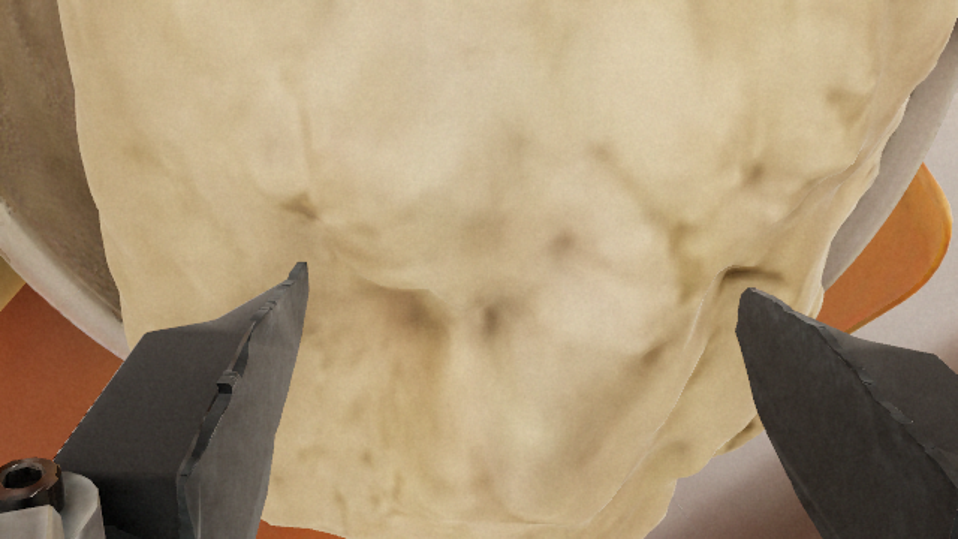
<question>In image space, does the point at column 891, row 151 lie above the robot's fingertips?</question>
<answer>Yes.</answer>
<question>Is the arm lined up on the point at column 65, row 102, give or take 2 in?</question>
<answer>No</answer>
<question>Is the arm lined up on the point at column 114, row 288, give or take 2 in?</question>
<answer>No</answer>
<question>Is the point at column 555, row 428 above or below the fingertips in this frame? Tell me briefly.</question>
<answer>The point at column 555, row 428 appears below the fingertips in the frame.</answer>
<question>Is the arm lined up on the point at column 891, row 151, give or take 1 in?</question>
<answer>No</answer>
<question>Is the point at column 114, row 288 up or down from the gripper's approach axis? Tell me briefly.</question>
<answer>Move down.</answer>
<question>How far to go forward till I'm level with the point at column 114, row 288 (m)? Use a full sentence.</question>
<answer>The remaining forward travel before the fingers are even with the point at column 114, row 288 is 0.069 m.</answer>
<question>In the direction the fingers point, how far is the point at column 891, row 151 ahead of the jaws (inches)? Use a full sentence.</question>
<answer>Ignoring sideways offset, the point at column 891, row 151 is ahead of the fingertips along the tool axis by 2.1 in.</answer>
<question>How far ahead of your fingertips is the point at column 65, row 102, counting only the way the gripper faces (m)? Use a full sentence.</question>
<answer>The approach depth from the fingertips to the point at column 65, row 102 is about 0.084 m.</answer>
